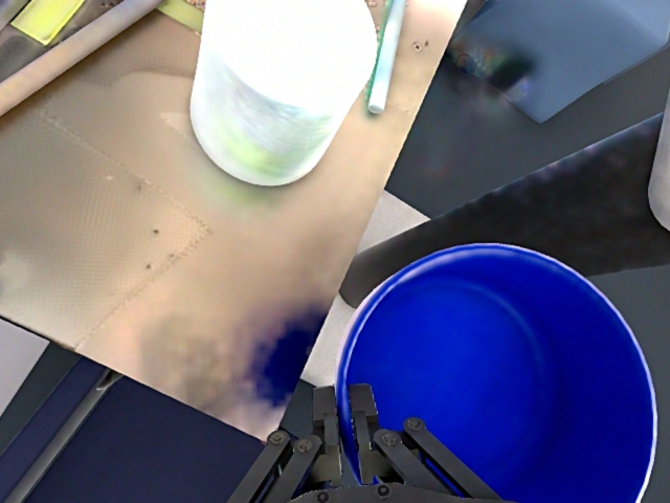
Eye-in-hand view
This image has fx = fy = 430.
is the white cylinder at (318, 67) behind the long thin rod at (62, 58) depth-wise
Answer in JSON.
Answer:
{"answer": false}
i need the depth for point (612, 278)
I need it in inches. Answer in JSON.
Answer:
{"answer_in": 64}
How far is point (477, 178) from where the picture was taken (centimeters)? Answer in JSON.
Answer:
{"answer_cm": 150}
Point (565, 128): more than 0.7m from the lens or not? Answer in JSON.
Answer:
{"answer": true}
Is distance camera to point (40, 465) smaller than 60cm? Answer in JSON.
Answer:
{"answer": true}
